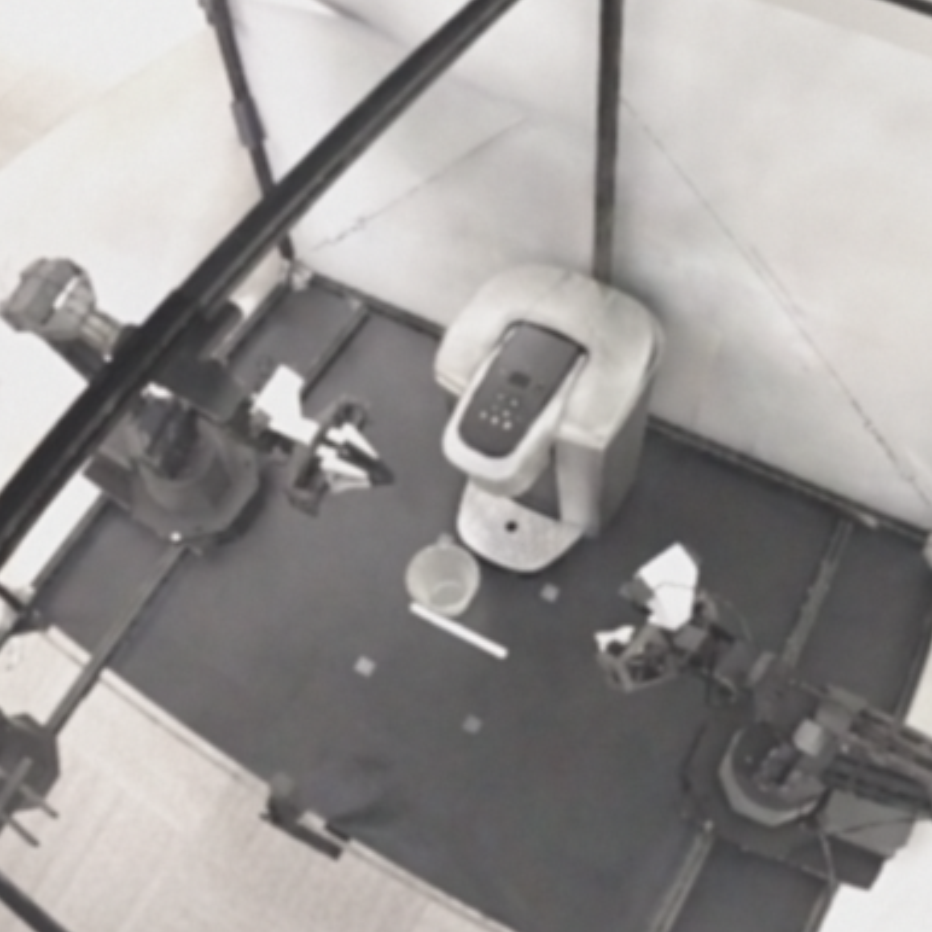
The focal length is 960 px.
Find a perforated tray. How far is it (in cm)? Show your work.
Pixel: (525, 522)
Edges: (461, 511), (559, 554)
Size in pixels = √((559 − 461)² + (554 − 511)²) = 107 px
Real size ≈ 15.4 cm
Distance = focal length × real size / size in pixels = 960 × 15.4 / 107 = 138.2 cm
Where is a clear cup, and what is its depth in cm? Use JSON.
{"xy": [428, 580], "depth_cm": 129.5}
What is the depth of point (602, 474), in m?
1.18
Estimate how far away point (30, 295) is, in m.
1.01
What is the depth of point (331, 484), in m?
1.11
